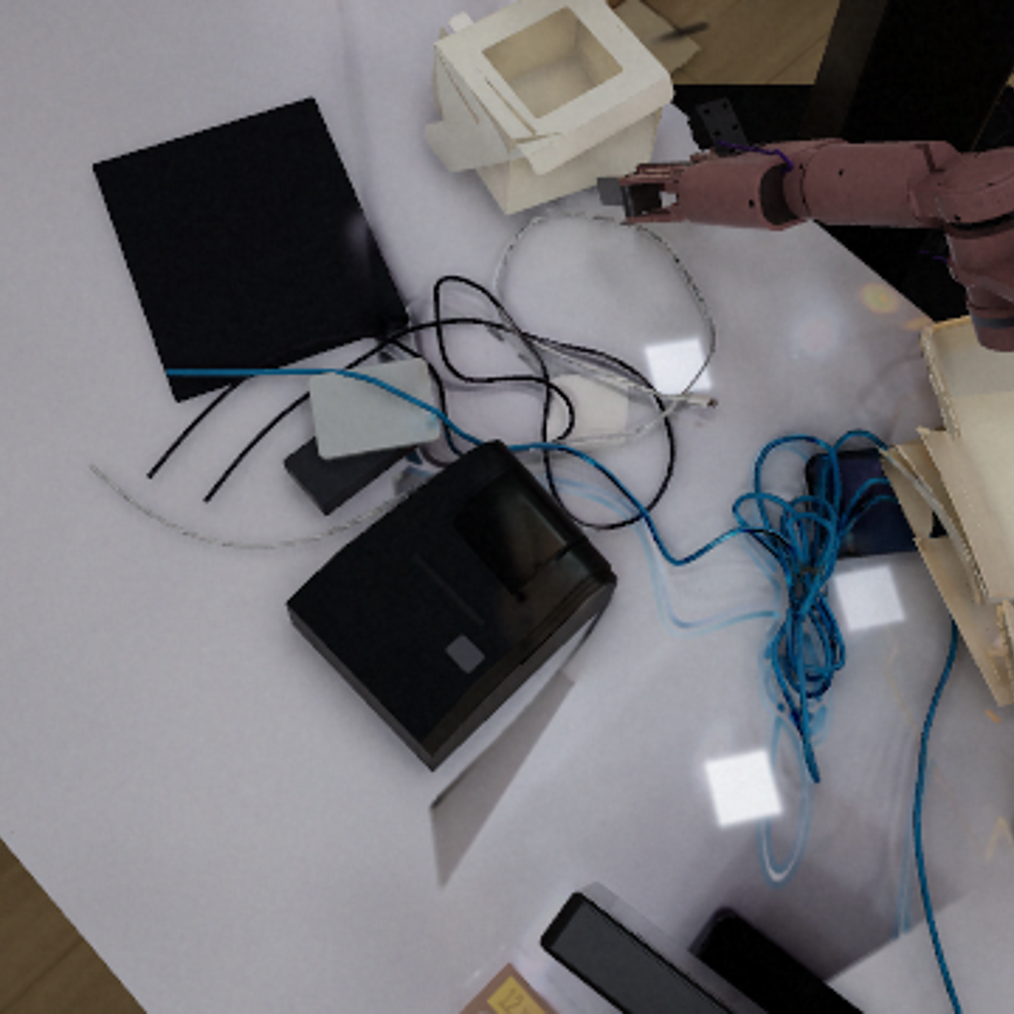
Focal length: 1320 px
Q: To pick up the black receipt printer, how wide is it across?
A: 0.117 metres
B: 0.177 metres
A: B
